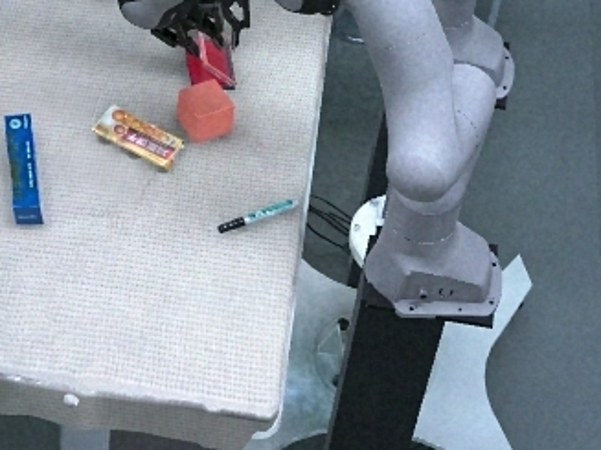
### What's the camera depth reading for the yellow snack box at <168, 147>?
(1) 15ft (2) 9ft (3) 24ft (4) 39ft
2

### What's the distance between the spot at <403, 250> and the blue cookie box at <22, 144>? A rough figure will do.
2ft

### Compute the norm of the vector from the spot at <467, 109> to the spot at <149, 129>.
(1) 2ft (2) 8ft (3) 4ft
1

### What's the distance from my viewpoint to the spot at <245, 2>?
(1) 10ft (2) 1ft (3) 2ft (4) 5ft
1

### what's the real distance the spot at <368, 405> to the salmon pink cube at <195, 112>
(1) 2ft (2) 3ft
1

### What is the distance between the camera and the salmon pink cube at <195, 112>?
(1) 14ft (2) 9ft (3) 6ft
2

